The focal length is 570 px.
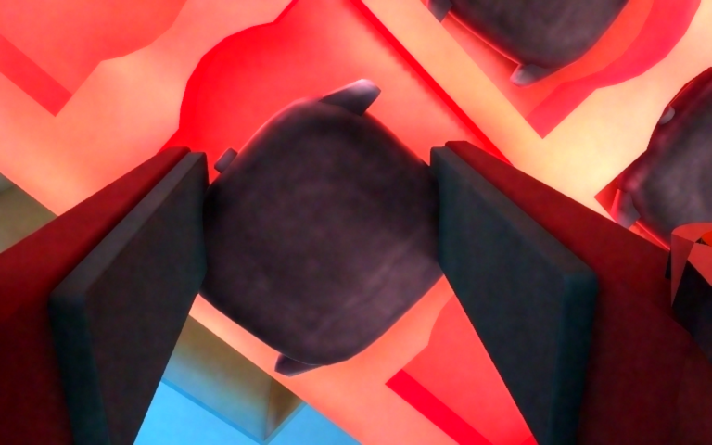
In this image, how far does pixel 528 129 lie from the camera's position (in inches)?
4.85

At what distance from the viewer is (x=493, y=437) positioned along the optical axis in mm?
173

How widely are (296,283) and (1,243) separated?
20.79 inches

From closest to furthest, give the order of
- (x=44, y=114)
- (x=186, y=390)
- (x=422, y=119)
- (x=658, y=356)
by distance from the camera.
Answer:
(x=658, y=356) → (x=44, y=114) → (x=422, y=119) → (x=186, y=390)

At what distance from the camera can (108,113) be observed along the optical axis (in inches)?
4.53

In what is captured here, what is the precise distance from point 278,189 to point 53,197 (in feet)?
0.187

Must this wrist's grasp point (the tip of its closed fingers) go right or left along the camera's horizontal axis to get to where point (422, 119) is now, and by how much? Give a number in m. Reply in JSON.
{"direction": "right", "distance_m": 0.023}

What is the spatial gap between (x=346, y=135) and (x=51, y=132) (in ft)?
0.213

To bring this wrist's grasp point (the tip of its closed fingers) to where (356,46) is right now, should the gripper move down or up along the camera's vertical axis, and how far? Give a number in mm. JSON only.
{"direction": "up", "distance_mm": 36}

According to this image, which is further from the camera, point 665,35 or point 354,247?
point 665,35

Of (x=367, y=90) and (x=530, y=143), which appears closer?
(x=367, y=90)

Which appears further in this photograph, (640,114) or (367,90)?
(640,114)

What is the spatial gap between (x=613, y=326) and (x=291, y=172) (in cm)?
5.9

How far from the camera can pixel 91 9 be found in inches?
4.89

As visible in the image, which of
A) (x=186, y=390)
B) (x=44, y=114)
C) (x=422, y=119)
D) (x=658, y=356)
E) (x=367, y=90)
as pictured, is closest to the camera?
(x=658, y=356)

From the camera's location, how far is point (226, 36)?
4.41 inches

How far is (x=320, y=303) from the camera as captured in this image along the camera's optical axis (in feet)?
0.337

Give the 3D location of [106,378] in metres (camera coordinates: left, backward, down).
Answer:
(0.022, -0.051, 0.014)

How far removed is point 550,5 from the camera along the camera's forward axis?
119mm

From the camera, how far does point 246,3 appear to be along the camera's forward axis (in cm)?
11.0

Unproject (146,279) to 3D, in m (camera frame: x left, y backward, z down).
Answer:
(0.024, -0.064, 0.006)

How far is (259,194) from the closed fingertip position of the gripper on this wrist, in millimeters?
16

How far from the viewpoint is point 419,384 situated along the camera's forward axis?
0.164 metres

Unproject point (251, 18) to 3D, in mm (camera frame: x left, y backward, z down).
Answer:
(21, -111, -40)

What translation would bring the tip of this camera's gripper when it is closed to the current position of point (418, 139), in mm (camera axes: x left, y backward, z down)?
(-22, -33, -16)

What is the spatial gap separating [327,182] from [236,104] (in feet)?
0.164
